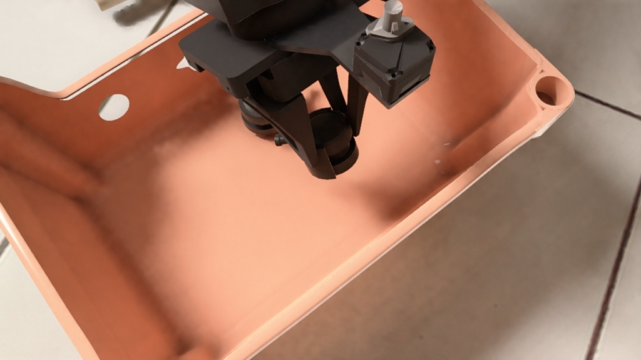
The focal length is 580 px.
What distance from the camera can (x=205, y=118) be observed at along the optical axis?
1.488 ft

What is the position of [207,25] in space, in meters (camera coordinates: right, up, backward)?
(-0.062, 0.086, -0.319)

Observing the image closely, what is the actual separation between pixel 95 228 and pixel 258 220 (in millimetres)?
117

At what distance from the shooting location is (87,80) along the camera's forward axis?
0.385 meters

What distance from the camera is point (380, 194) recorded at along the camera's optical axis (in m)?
0.435

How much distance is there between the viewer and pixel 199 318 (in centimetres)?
40.1

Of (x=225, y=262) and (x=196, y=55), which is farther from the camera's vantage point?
(x=225, y=262)

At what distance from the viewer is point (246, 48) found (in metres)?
0.288

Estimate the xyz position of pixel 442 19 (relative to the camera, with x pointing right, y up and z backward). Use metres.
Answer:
(0.083, 0.108, -0.389)

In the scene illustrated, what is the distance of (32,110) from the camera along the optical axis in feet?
1.208

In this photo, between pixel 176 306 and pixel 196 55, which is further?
pixel 176 306

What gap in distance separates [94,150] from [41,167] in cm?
4.9

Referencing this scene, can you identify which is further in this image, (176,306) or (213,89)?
(213,89)

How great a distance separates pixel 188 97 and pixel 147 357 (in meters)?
0.201

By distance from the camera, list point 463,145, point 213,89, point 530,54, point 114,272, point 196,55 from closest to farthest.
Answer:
point 196,55 < point 530,54 < point 114,272 < point 463,145 < point 213,89

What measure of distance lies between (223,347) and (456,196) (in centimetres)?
19.1

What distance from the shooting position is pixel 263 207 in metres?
0.430

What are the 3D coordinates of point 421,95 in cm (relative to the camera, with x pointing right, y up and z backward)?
(7.9, 6.6, -45.0)

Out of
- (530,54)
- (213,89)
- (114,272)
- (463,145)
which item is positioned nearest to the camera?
(530,54)

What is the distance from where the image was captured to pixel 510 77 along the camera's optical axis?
0.366 metres

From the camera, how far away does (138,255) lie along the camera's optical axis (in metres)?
0.415

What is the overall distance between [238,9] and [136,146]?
0.215 meters

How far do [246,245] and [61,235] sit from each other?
0.406 ft
